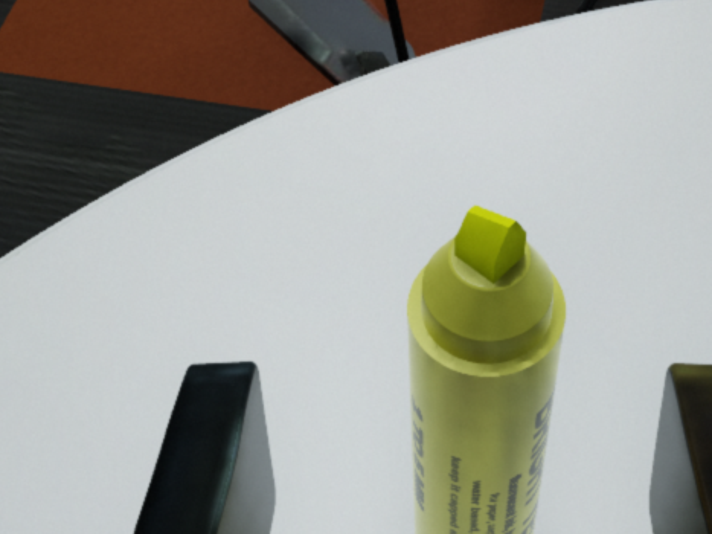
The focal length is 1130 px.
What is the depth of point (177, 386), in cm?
21.5
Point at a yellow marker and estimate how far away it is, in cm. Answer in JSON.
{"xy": [487, 318], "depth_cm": 10.5}
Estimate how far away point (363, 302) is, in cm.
22.5
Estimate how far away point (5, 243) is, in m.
1.14
